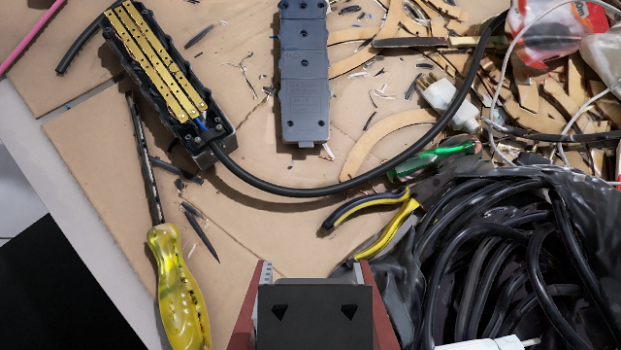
<question>Distance of the brass contact strips seen at (134, 50) from the lens in inches?</question>
<answer>12.9 in</answer>
<question>I need to know: is the curved tan strip seen at (359, 32) nearer the camera than the spot at (270, 250) is?</question>
<answer>no</answer>
<question>What's the range from the camera to the green handled screwdriver seen at (435, 156) in inches?</question>
<answer>13.6 in</answer>
<question>The spot at (287, 312) or the spot at (62, 155): which one is farther away from the camera?</question>
<answer>the spot at (62, 155)</answer>
<question>Estimate, in the real 3D scene, the distance from the curved tan strip seen at (359, 32) to the spot at (287, 312). (in inches)</question>
<answer>14.7 in</answer>
<question>is the spot at (370, 125) more distant from the lens than the spot at (249, 297)</question>
<answer>yes</answer>
